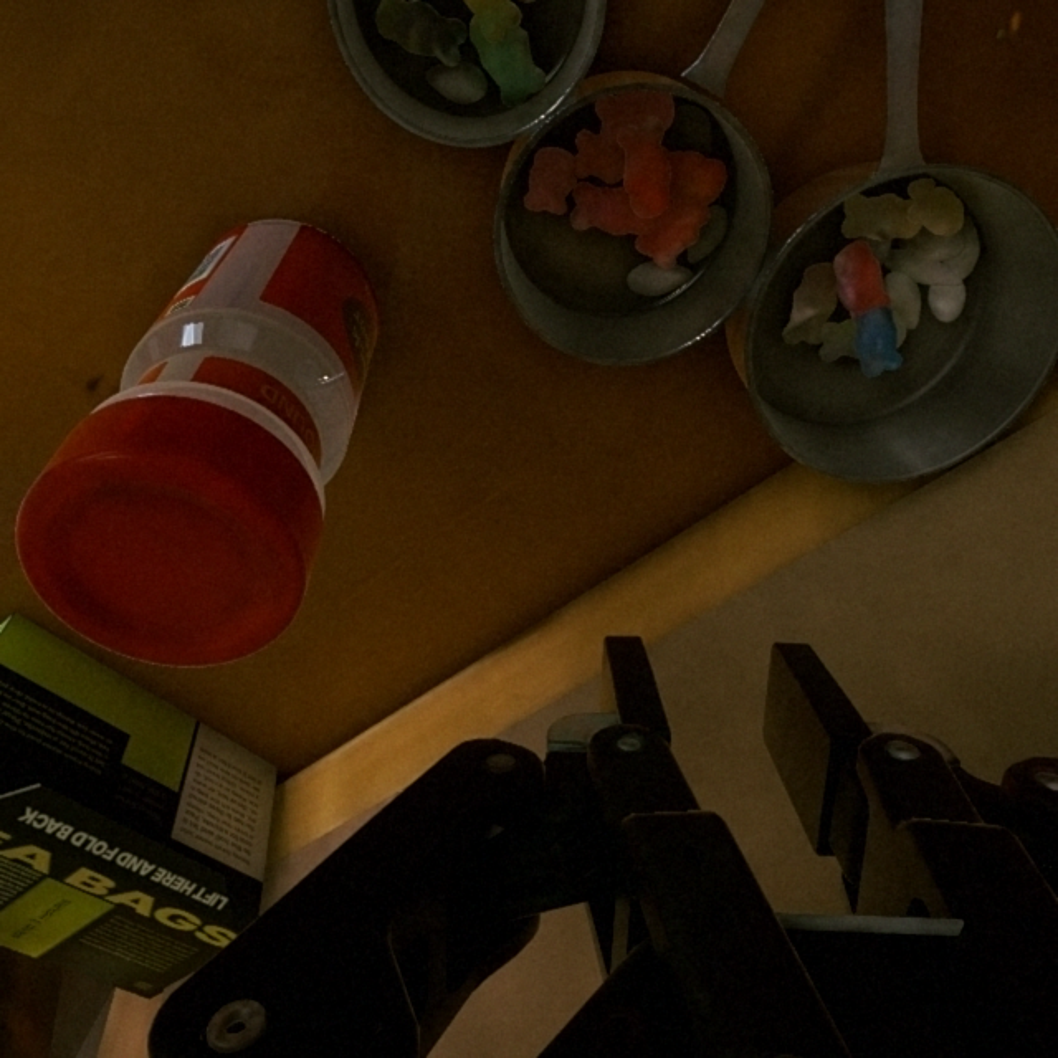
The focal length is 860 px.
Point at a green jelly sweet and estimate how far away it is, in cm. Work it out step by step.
Pixel: (410, 20)
Edges: (376, 12), (460, 42)
Size in the image = sqrt((460 - 376)^2 + (42 - 12)^2) = 89 px
True size ≈ 2.1 cm
Distance from the camera = focal length * true size / size in the image = 860 * 2.1 / 89 = 20.3 cm
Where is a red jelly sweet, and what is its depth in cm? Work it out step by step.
Pixel: (693, 212)
Edges: (651, 256), (701, 201)
Size in the image = sqrt((701 - 651)^2 + (256 - 201)^2) = 74 px
True size ≈ 2.0 cm
Distance from the camera = focal length * true size / size in the image = 860 * 2.0 / 74 = 23.2 cm
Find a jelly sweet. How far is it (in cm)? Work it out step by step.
Pixel: (815, 290)
Edges: (803, 340), (825, 262)
Size in the image = sqrt((825 - 803)^2 + (340 - 262)^2) = 81 px
True size ≈ 2.3 cm
Distance from the camera = focal length * true size / size in the image = 860 * 2.3 / 81 = 24.4 cm
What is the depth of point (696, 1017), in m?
0.074
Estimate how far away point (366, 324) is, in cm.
23.8
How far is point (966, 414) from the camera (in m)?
0.254
